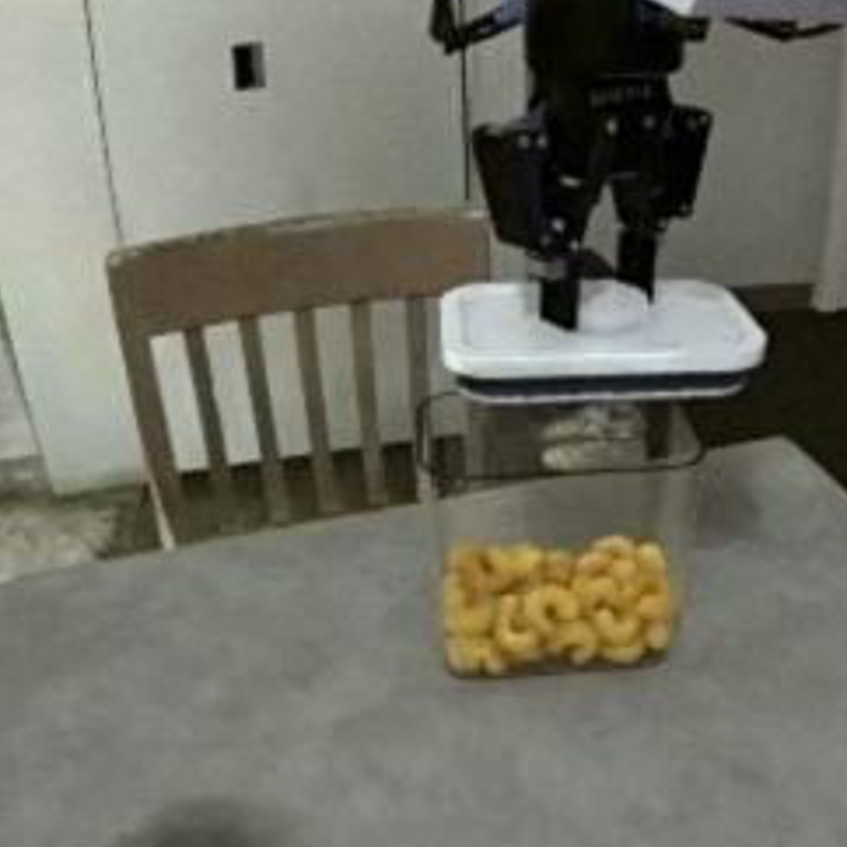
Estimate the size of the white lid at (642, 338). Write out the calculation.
Actual size ~ 15.8 cm
Edge pixels: (441, 345), (762, 335)
Apparent size = sqrt((762 - 441)**2 + (345 - 335)**2) = 321 px
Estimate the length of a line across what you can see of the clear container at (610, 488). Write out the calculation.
Actual size ~ 14.8 cm
Edge pixels: (427, 537), (693, 537)
Apparent size = 693 - 427 = 266 px
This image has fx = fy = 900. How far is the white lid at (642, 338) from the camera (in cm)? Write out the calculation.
Distance = focal length * actual size / apparent size = 900 * 15.8 / 321 = 44.3 cm
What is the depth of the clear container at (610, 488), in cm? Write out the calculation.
Distance = focal length * actual size / apparent size = 900 * 14.8 / 266 = 50.1 cm
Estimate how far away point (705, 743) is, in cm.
49.6
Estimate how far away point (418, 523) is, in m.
0.689
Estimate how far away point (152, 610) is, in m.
0.602
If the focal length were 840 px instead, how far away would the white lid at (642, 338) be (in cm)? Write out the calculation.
Distance = focal length * actual size / apparent size = 840 * 15.8 / 321 = 41.3 cm
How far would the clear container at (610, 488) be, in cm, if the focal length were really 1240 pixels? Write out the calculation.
Distance = focal length * actual size / apparent size = 1240 * 14.8 / 266 = 69.0 cm
